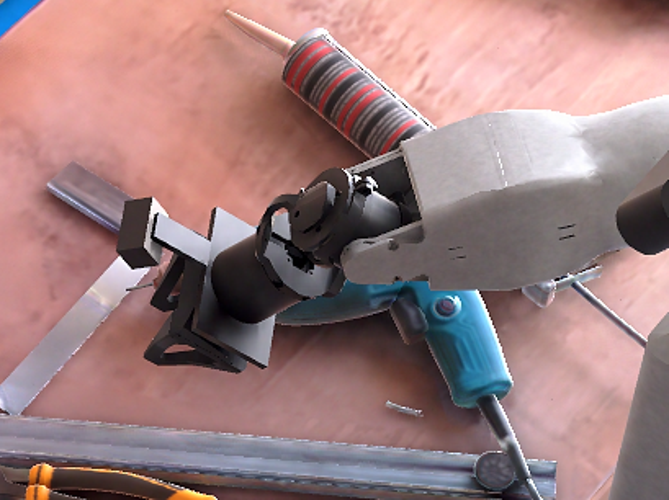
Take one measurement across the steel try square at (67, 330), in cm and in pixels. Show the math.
Physical size: about 2.7 cm
Opposite edges: (57, 321), (82, 344)
Apparent size = sqrt((82 - 57)^2 + (344 - 321)^2) = 34 px
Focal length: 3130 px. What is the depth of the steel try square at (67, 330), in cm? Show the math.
Depth = focal length * physical size / apparent size = 3130 * 2.7 / 34 = 248.6 cm
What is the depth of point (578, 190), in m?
2.086
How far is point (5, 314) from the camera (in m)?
2.358
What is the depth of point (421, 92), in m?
2.483
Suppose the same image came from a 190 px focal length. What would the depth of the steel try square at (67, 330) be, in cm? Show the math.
Depth = focal length * physical size / apparent size = 190 * 2.7 / 34 = 15.1 cm
